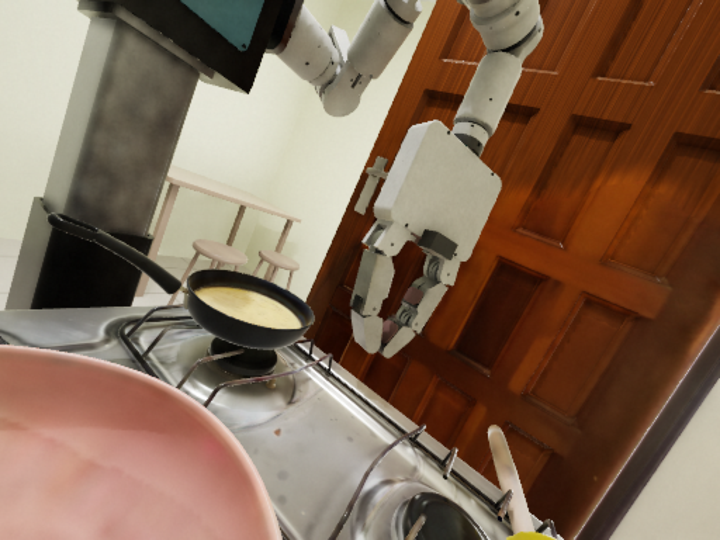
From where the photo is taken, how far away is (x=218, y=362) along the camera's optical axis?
0.298m

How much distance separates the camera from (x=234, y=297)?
35.7 cm

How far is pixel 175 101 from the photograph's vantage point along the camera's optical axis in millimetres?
521

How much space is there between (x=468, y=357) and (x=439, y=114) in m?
0.607

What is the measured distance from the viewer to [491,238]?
697mm

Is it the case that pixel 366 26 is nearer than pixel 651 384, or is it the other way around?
pixel 651 384

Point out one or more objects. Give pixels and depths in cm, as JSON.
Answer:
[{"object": "black frying pan", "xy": [269, 341], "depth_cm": 29.2}, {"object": "black wire grate", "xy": [450, 460], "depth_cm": 26.8}, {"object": "wooden spatula", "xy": [504, 471], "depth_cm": 31.5}]

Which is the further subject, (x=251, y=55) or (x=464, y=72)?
(x=464, y=72)

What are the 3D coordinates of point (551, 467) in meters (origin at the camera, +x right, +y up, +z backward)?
(0.382, -0.393, -0.615)

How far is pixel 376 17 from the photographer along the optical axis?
2.063 ft

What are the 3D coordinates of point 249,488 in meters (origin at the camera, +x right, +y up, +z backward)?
(-0.034, -0.067, -0.094)

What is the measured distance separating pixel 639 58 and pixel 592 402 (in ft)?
2.222

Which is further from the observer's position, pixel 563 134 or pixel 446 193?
pixel 563 134

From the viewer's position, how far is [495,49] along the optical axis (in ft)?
1.287

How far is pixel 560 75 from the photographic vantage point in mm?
655

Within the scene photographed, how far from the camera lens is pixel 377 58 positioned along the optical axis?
683 millimetres

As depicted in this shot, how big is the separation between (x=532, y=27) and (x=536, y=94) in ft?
1.207

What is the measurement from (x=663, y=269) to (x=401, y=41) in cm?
68.1
